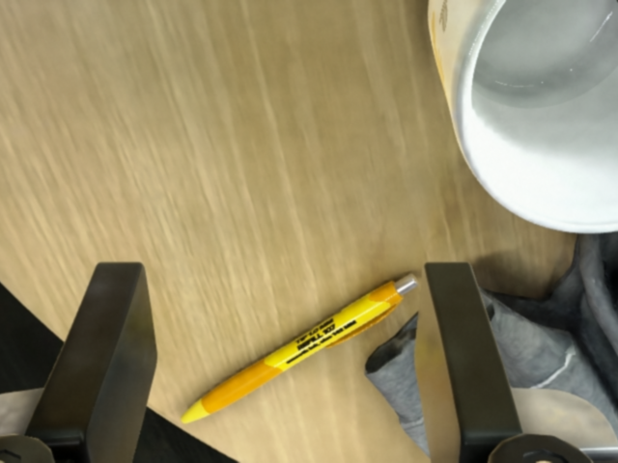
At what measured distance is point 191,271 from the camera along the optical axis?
13.05 inches

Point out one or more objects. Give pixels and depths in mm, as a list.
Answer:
- yellow pen [355,313]: 337 mm

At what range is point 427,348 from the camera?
11.2 cm

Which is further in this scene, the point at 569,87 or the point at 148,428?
the point at 148,428

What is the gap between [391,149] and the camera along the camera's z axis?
0.305 m

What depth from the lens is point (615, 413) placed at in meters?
0.326

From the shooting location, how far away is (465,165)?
31.1 cm

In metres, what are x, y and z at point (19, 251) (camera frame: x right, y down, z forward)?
(-0.125, 0.009, 0.321)

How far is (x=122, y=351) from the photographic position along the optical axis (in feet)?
0.337

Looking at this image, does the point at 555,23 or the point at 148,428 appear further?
the point at 148,428

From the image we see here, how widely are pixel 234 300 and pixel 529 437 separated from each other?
267 millimetres

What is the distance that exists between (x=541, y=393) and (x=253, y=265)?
0.243m

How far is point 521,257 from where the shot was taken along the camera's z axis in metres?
0.338

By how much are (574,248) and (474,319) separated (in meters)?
0.253

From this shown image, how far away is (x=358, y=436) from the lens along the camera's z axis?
394 millimetres

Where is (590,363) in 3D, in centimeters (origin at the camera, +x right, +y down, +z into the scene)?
(12.2, 5.7, 32.2)

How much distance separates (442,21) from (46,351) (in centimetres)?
122.6

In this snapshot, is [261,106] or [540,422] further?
[261,106]
